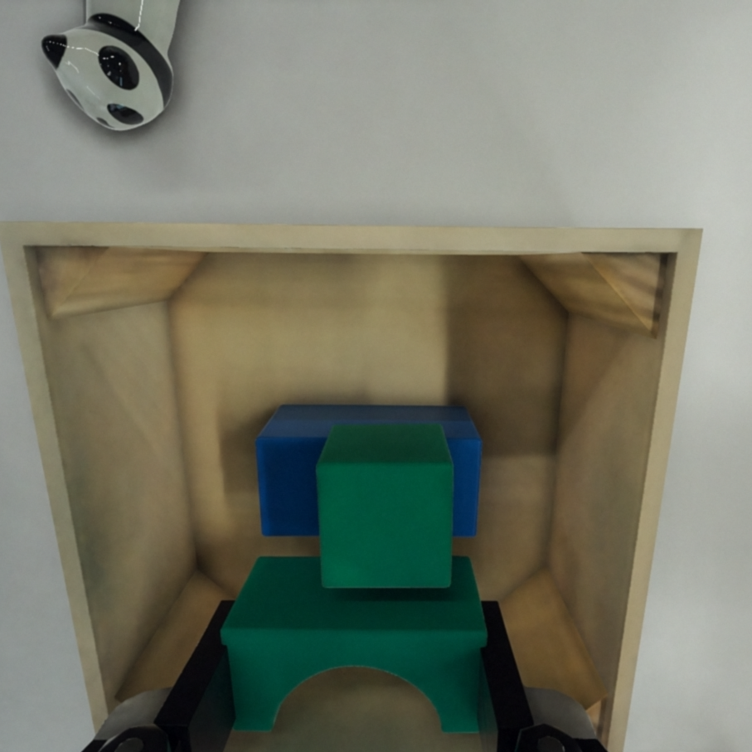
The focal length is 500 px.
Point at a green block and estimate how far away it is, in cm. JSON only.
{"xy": [366, 477], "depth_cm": 10.3}
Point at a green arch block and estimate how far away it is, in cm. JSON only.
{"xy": [441, 630], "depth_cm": 11.1}
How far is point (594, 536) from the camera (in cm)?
13.3
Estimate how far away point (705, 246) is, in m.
0.152
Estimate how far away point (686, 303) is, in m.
0.096
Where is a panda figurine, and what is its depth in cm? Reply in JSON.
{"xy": [114, 36], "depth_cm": 12.3}
